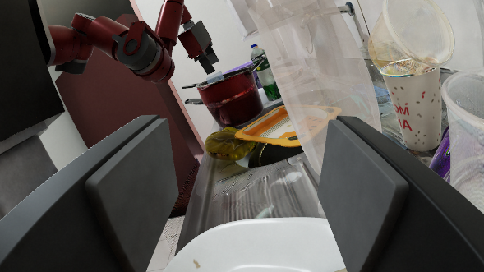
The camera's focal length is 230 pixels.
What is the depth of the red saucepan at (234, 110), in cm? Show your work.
Actual span: about 16.1 cm
Edge pixels: (215, 120), (261, 99)
Span in pixels = sqrt((261 - 215)^2 + (120 - 99)^2) = 51 px
Distance from the camera = focal length * actual span / span in pixels = 230 * 16.1 / 51 = 72.6 cm
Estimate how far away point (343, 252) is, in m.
0.047
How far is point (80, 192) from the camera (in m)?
0.028
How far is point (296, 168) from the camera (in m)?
0.362
